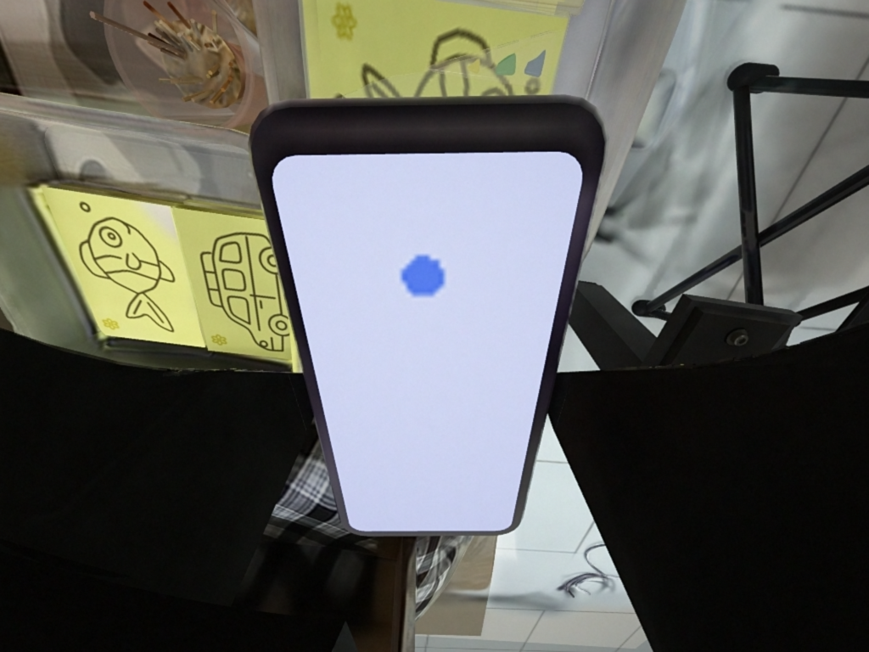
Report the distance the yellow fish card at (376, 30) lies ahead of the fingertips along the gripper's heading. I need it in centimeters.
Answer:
12.2
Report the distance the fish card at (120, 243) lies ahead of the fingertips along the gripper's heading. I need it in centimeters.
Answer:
14.7
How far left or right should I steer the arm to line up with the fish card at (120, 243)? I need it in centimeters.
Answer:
left 22.2
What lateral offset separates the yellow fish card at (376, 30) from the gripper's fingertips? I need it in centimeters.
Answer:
left 2.6
